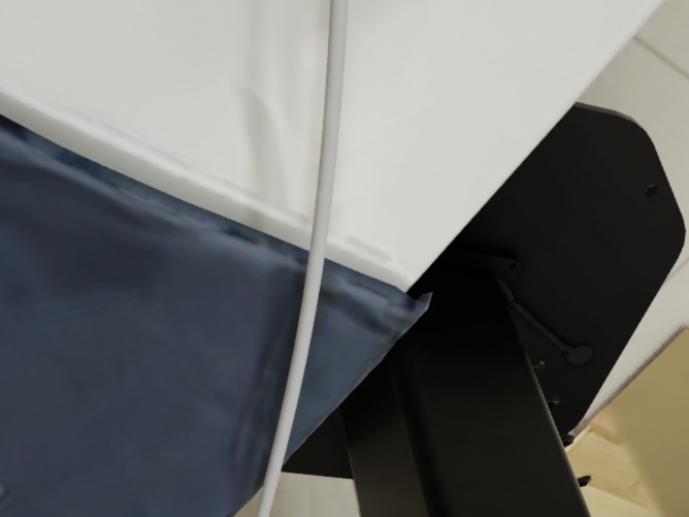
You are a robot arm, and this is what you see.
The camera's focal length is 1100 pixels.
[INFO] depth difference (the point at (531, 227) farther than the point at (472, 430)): 7.5 inches.
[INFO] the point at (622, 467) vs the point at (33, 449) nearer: The point at (33, 449).
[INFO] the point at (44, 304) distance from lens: 13.9 inches.
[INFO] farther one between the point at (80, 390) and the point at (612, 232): The point at (612, 232).
